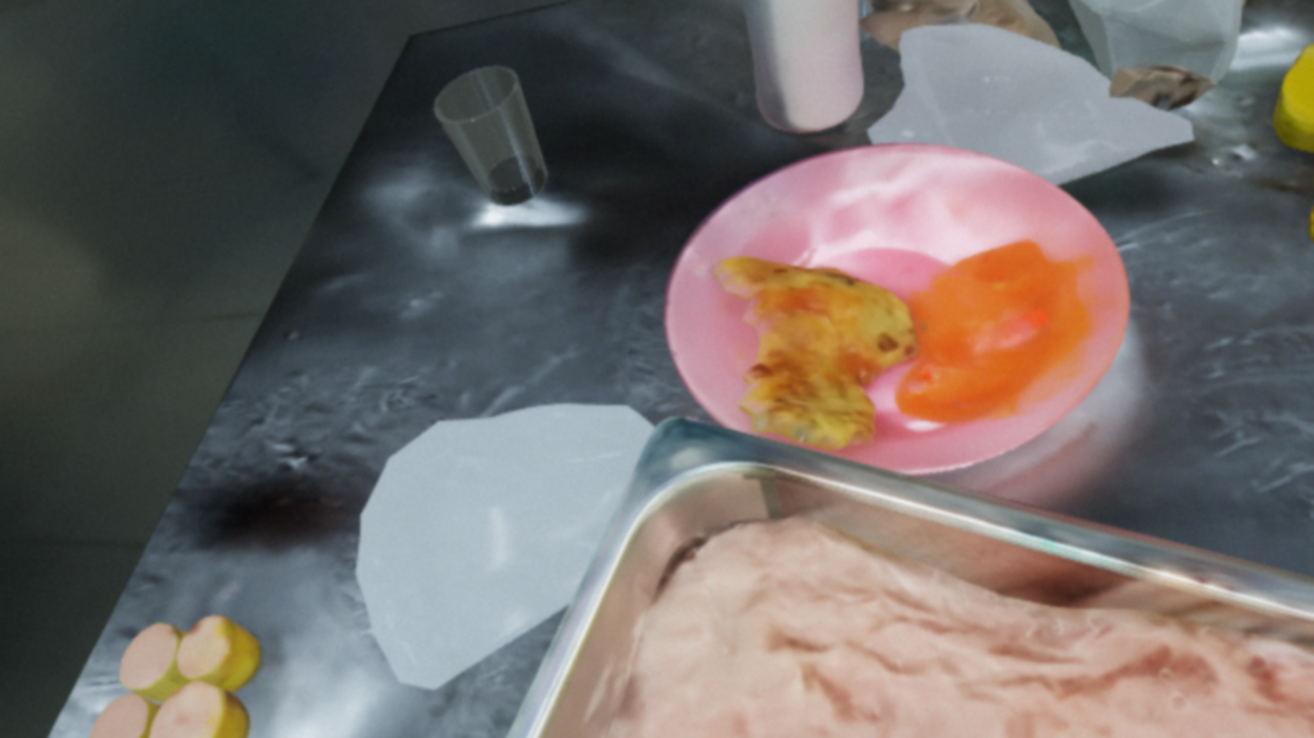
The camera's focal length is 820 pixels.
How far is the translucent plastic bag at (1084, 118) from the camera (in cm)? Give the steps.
Actual size ≈ 16.3 cm
Opposite edges: (905, 78), (1186, 142)
Apparent size = √((1186 - 905)² + (142 - 78)²) = 288 px
Depth = focal length × actual size / apparent size = 820 × 16.3 / 288 = 46.4 cm
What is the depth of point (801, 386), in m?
0.411
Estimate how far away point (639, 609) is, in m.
0.356
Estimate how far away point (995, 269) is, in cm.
44.5
